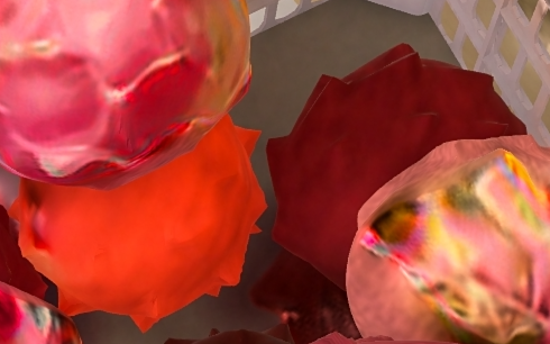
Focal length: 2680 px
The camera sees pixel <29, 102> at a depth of 83.1 cm.
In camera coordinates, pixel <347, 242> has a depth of 92.3 cm.
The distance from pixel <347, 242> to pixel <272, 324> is 7.1 cm.
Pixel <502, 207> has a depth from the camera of 86.3 cm.
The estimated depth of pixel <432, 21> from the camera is 103.2 cm.
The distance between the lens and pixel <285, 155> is 94.1 cm.
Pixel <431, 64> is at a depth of 94.7 cm.
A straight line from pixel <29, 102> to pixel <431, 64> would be 17.6 cm long.
